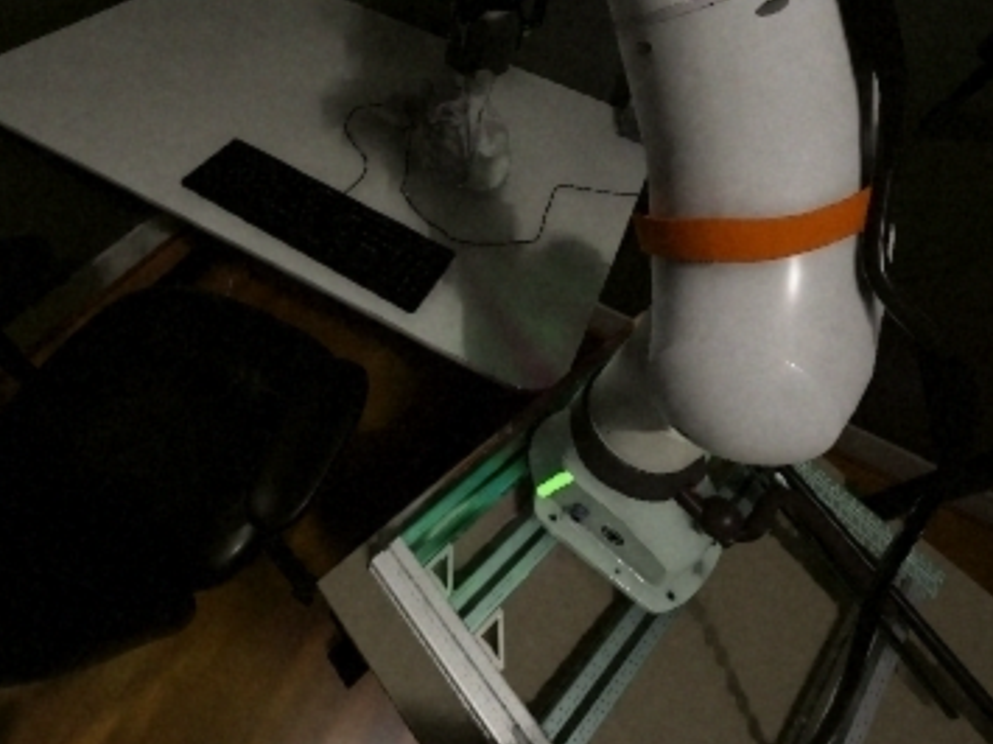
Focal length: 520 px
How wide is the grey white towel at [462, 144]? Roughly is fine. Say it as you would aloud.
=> twenty-one centimetres
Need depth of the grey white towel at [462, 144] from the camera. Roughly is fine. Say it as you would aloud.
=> ninety-four centimetres
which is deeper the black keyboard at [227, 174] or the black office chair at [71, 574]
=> the black keyboard
